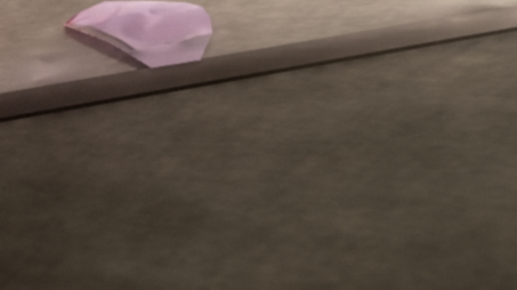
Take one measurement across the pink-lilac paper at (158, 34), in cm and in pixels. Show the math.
Actual size ~ 24.8 cm
Edge pixels: (81, 31), (209, 37)
Size in the image = sqrt((209 - 81)**2 + (37 - 31)**2) = 128 px
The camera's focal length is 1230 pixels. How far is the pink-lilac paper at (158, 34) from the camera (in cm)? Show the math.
Depth = focal length * actual size / size in the image = 1230 * 24.8 / 128 = 238.3 cm
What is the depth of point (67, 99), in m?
2.076
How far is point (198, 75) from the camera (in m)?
2.141
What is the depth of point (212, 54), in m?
2.248
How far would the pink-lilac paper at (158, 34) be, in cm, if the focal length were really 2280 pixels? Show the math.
Depth = focal length * actual size / size in the image = 2280 * 24.8 / 128 = 441.8 cm
